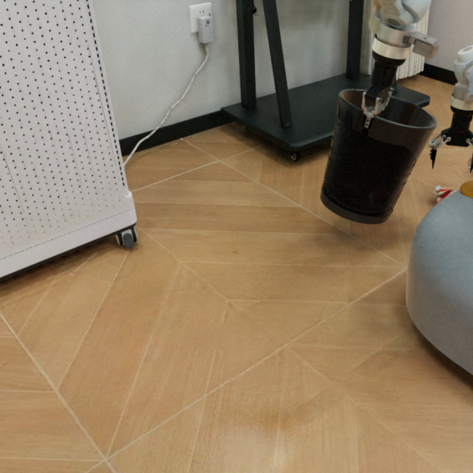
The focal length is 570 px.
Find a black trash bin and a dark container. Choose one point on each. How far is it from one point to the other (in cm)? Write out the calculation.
Black trash bin: pixel (353, 183), depth ≈ 131.7 cm
Dark container: pixel (393, 129), depth ≈ 122.6 cm
Gap across the image ≈ 13.4 cm
Depth gap = 131.7 - 122.6 = 9.1 cm
Total distance = sqrt(gap across the image^2 + depth gap^2) = sqrt(13.4^2 + 9.1^2) = 16.2 cm
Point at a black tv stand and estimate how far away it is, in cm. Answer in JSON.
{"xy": [284, 119], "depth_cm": 189.9}
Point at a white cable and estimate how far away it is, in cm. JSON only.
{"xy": [184, 94], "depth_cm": 194.8}
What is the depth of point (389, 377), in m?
1.12
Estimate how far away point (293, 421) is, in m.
1.02
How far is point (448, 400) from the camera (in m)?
1.07
